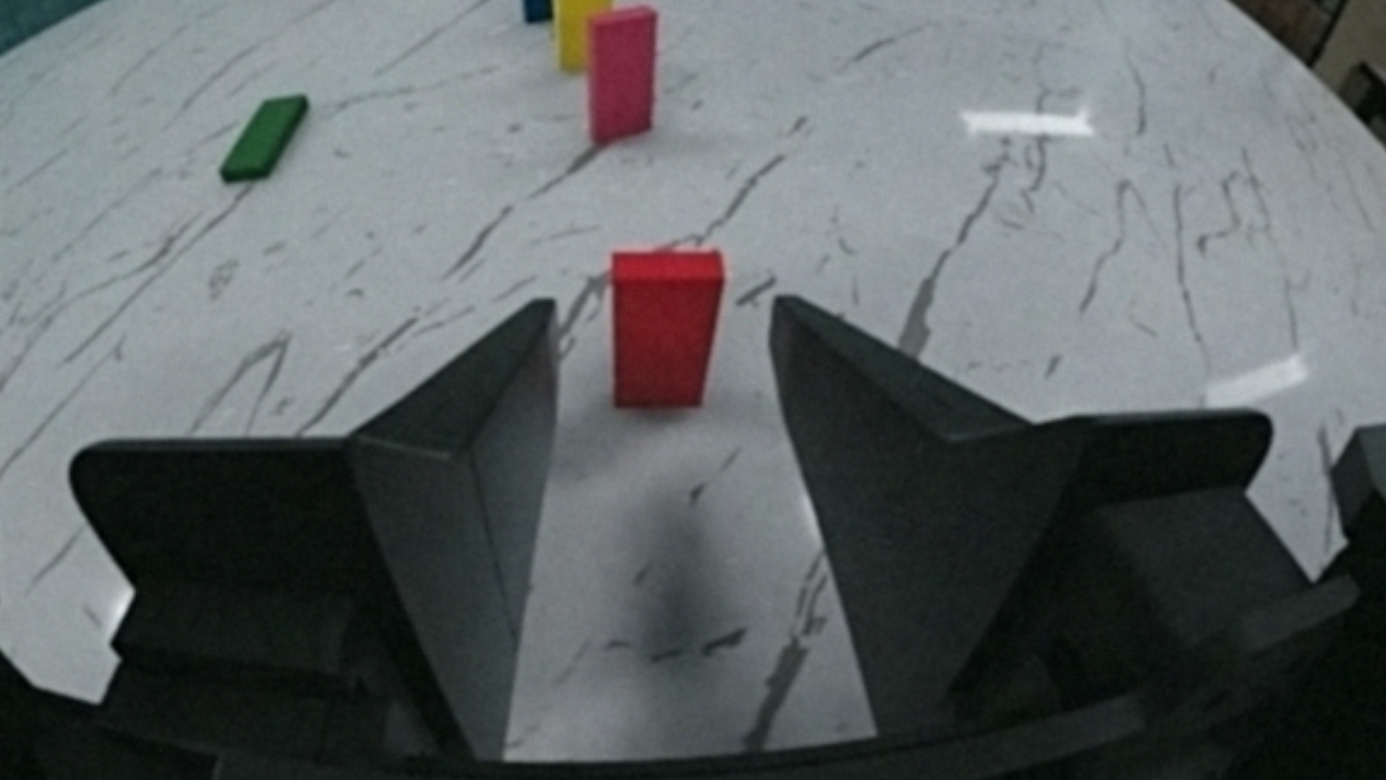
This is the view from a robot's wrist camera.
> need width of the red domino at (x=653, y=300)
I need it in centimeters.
2.0 centimetres
